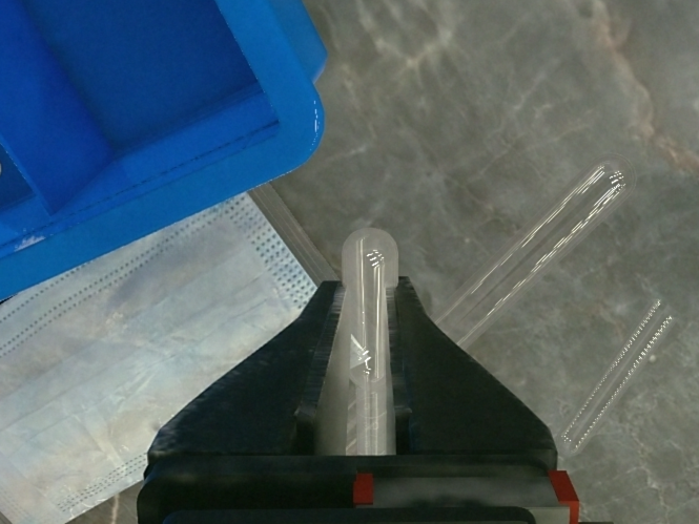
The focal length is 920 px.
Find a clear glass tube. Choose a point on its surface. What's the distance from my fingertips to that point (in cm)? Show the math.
Where the fingertips would meet: at (371, 336), depth ≈ 21.4 cm
Clear glass tube: at (642, 344), depth ≈ 34.4 cm
Forward = object depth − fingertip depth = 34.4 − 21.4 = 13.0 cm
Right of the fingertips ≈ 9.9 cm
Down from the fingertips ≈ 1.9 cm
Distance = √(forward² + right² + down²) = √(13.0² + 9.9² + 1.9²) = 16.5 cm
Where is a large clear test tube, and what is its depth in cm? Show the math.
Position in the image: (591, 182)
Opposite edges: (520, 229), (554, 265)
Apparent size = √((554 − 520)² + (265 − 229)²) = 50 px
True size ≈ 1.7 cm
Depth = focal length × true size ÷ apparent size = 920 × 1.7 ÷ 50 = 31.3 cm
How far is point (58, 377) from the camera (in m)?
0.358
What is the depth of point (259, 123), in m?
0.254
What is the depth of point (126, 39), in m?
0.305
